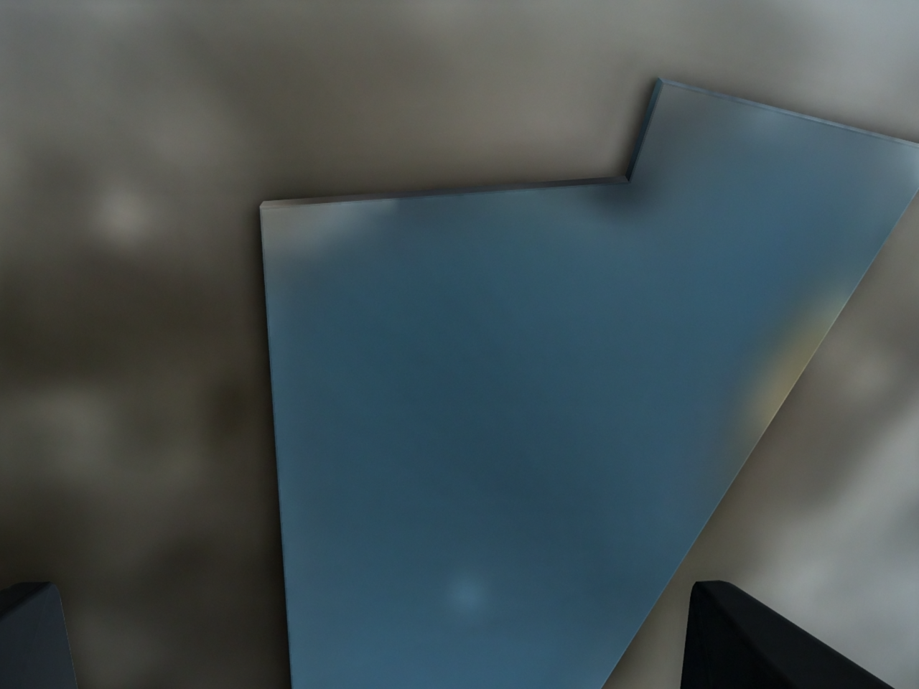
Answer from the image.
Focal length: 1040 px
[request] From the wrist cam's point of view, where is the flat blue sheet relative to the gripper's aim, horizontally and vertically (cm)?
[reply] right: 1.6 centimetres; up: 1.5 centimetres
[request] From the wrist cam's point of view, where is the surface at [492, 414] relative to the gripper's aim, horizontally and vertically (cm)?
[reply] right: 0.9 centimetres; up: 1.8 centimetres
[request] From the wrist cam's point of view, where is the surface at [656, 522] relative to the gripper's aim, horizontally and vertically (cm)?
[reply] right: 2.3 centimetres; up: 0.8 centimetres
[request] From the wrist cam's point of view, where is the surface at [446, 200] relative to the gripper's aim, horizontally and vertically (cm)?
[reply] right: 0.6 centimetres; up: 3.6 centimetres
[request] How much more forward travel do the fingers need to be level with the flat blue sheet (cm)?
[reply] 0.6 centimetres
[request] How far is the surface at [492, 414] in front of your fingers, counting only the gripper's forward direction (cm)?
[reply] 0.6 centimetres
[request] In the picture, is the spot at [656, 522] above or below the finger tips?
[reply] above
